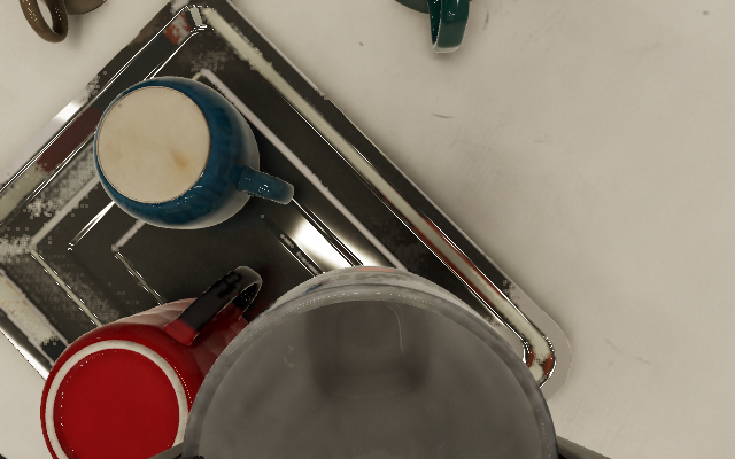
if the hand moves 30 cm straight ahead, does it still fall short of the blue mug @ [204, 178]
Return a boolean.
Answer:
false
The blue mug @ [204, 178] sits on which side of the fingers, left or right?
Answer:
I'd say left.
